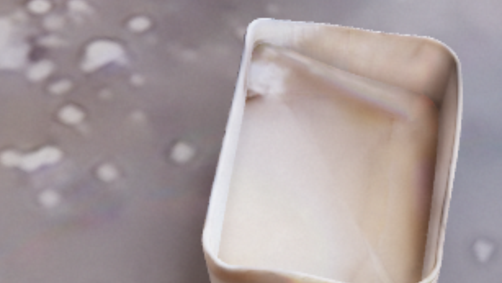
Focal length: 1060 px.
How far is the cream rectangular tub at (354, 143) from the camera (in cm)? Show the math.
Actual size ≈ 11.7 cm
Edge pixels: (217, 164), (450, 197)
Size in the image = sqrt((450 - 217)^2 + (197 - 164)^2) = 235 px
Depth = focal length * actual size / size in the image = 1060 * 11.7 / 235 = 52.8 cm
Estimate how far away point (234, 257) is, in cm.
52.5
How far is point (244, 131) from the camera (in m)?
0.560
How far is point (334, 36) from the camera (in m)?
0.581
